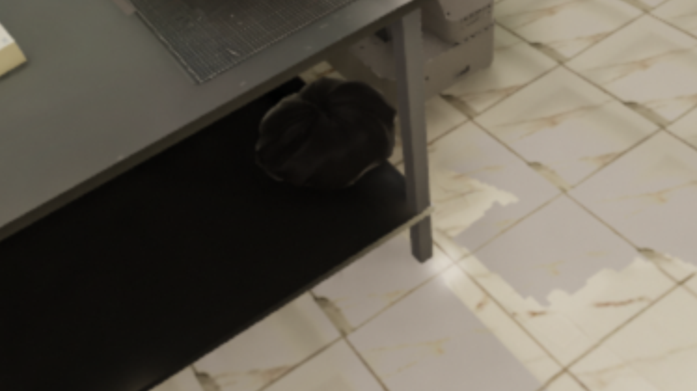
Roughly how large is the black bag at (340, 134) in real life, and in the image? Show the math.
True size: about 41.0 cm
Endpoints: (261, 123), (394, 143)
Apparent size = sqrt((394 - 261)^2 + (143 - 123)^2) = 134 px
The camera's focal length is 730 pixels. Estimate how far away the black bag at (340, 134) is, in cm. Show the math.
Distance from the camera = focal length * true size / apparent size = 730 * 41.0 / 134 = 223.4 cm
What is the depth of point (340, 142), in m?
2.117
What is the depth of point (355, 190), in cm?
223.4
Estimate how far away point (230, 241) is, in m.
2.206
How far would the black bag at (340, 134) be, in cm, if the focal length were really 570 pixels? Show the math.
Distance from the camera = focal length * true size / apparent size = 570 * 41.0 / 134 = 174.4 cm
